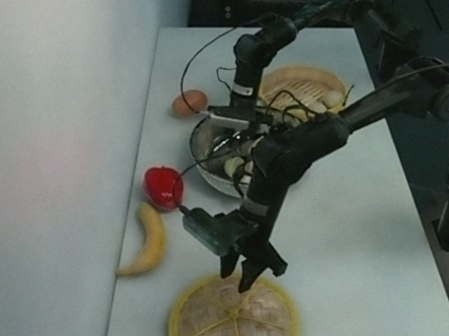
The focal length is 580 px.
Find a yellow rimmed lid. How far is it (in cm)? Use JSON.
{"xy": [221, 330], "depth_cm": 94.1}
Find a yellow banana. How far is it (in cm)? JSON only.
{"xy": [154, 249], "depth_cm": 106.7}
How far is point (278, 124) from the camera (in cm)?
134.5
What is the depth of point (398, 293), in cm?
104.4
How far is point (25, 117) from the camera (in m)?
0.59
